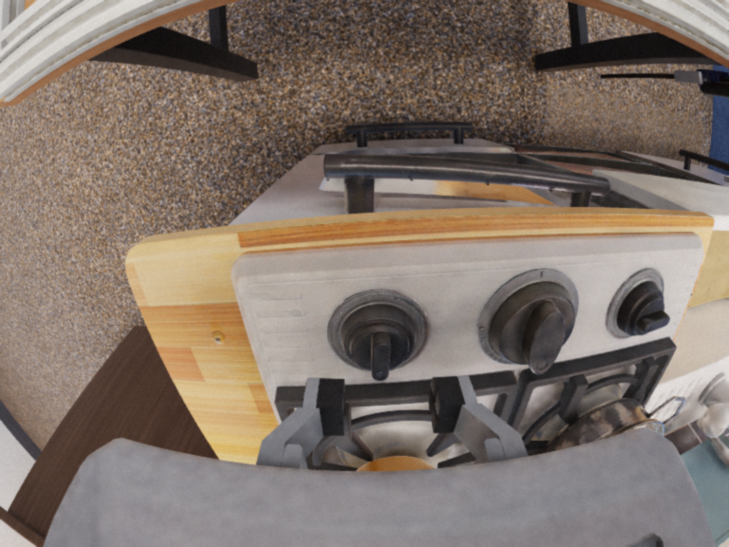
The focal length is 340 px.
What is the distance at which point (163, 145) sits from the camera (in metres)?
0.609

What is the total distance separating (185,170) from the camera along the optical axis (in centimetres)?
63.7

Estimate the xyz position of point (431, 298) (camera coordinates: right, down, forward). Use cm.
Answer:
(3.1, 1.2, 15.2)

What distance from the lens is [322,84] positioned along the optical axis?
570 mm

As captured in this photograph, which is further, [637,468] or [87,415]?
[87,415]

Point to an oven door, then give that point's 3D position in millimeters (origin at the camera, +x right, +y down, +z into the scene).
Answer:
[375,148], at (16, -182, 468)

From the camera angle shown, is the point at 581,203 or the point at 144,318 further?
the point at 581,203

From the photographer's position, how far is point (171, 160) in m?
0.626

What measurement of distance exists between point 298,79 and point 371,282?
0.576m

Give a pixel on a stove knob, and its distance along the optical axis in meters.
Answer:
(392, 330), 0.142 meters

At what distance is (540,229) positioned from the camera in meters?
0.149

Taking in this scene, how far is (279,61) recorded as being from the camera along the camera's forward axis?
1.789 ft

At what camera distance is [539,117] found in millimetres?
590

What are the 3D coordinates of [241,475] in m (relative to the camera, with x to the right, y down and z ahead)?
(-0.034, 0.055, 0.077)

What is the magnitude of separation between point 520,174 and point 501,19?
57.2 centimetres

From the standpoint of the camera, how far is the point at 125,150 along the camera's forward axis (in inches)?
23.84

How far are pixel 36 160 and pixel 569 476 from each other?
1171mm

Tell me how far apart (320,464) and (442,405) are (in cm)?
12.5
